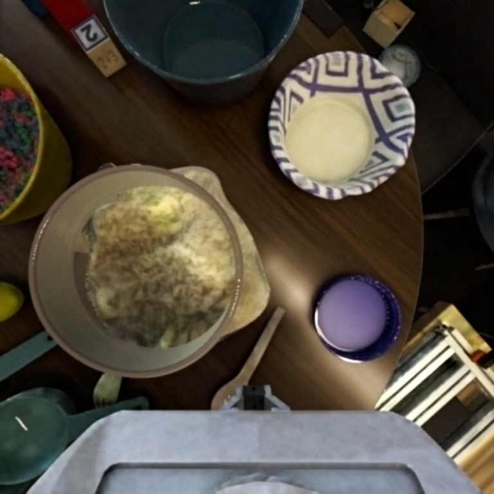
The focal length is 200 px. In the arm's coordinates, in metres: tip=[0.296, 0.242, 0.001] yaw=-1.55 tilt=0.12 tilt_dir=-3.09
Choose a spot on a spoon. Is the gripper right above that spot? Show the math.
Spoon: at (231, 386)
Spot straight below the gripper: (251, 364)
Error right in the picture ≈ -0.024 m
Error up in the picture ≈ -0.028 m
Picture right, in the arm's axes = (cos(yaw), sin(yaw)) = (cos(-1.55), sin(-1.55)) = (0.021, -1.000)
Picture up, in the arm's axes = (-sin(yaw), cos(yaw)) = (1.000, 0.021)
Move = error right × picture right + error up × picture up = -0.024 × (0.021, -1.000) + (-0.028) × (1.000, 0.021) = (-0.029, 0.023) m
Goal = tip + move = (0.296, 0.242) + (-0.029, 0.023) = (0.267, 0.265) m
Distance to move = √((-0.029)² + 0.023²) = 0.037 m
Lined up (within 0.02 m)? 0.037 ≥ 0.02, so no
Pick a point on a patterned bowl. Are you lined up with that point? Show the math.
Patterned bowl: at (355, 99)
Spot straight below the gripper: (251, 364)
Error right in the picture ≈ 0.119 m
Error up in the picture ≈ 0.303 m
Picture right, in the arm's axes = (cos(yaw), sin(yaw)) = (cos(-1.55), sin(-1.55)) = (0.021, -1.000)
Picture up, in the arm's axes = (-sin(yaw), cos(yaw)) = (1.000, 0.021)
Move = error right × picture right + error up × picture up = 0.119 × (0.021, -1.000) + 0.303 × (1.000, 0.021) = (0.305, -0.113) m
Goal = tip + move = (0.296, 0.242) + (0.305, -0.113) = (0.601, 0.129) m
Distance to move = √(0.305² + (-0.113)²) = 0.325 m
Lined up (within 0.02 m)? 0.325 ≥ 0.02, so no
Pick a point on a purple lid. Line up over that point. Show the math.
Purple lid: at (347, 307)
Spot straight below the gripper: (251, 364)
Error right in the picture ≈ 0.112 m
Error up in the picture ≈ 0.063 m
Picture right, in the arm's axes = (cos(yaw), sin(yaw)) = (cos(-1.55), sin(-1.55)) = (0.021, -1.000)
Picture up, in the arm's axes = (-sin(yaw), cos(yaw)) = (1.000, 0.021)
Move = error right × picture right + error up × picture up = 0.112 × (0.021, -1.000) + 0.063 × (1.000, 0.021) = (0.065, -0.111) m
Goal = tip + move = (0.296, 0.242) + (0.065, -0.111) = (0.361, 0.131) m
Distance to move = √(0.065² + (-0.111)²) = 0.129 m
Lined up before the move (within 0.02 m)? 0.129 ≥ 0.02, so no
